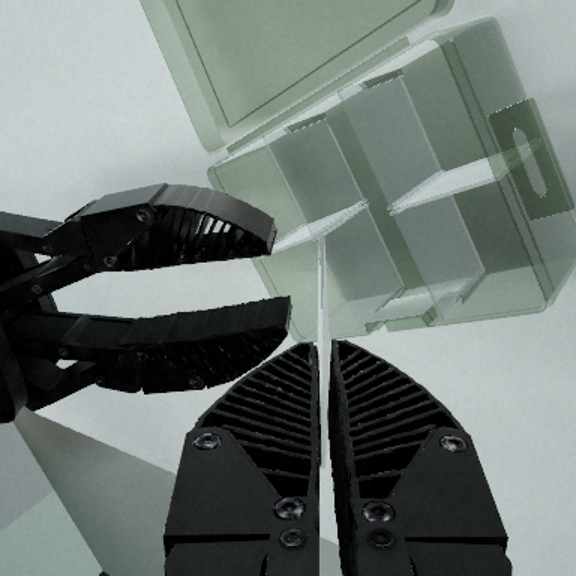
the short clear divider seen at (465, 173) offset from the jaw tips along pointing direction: 0.107 m
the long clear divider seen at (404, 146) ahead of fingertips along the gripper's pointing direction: 0.124 m
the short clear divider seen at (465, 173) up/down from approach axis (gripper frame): up: 0.040 m
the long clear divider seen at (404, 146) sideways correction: right: 0.040 m
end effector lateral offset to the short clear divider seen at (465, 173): right: 0.064 m
